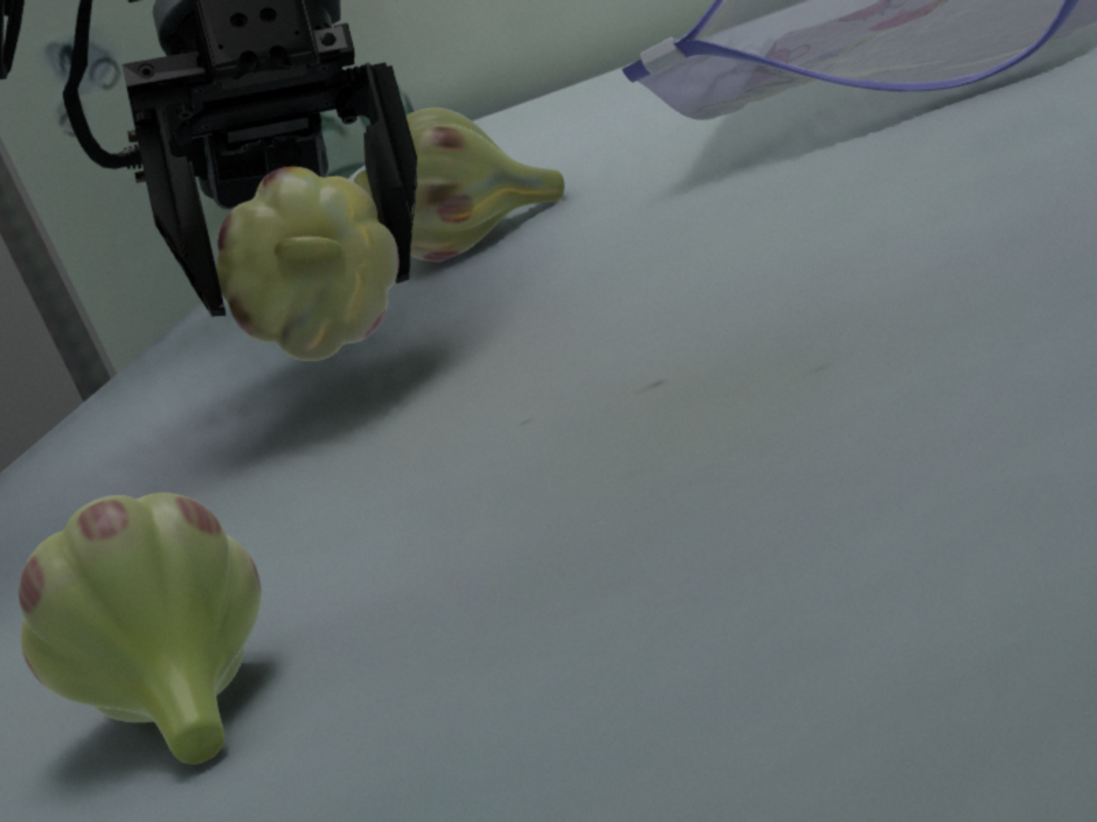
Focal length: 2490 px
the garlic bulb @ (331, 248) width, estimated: 5.7 cm
